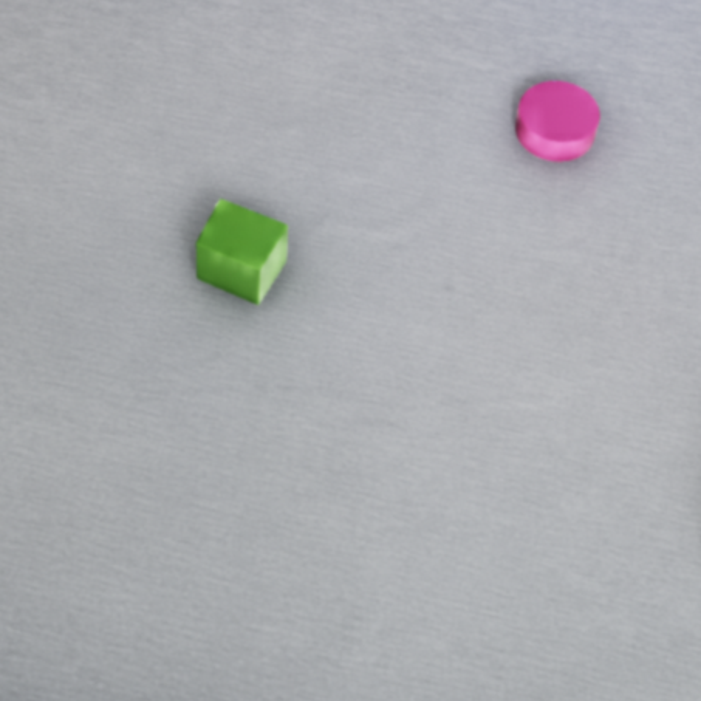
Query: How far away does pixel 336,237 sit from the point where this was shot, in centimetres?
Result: 74.2 cm
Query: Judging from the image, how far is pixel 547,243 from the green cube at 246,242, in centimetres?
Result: 12.9 cm
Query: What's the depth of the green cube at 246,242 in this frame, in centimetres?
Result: 70.7 cm
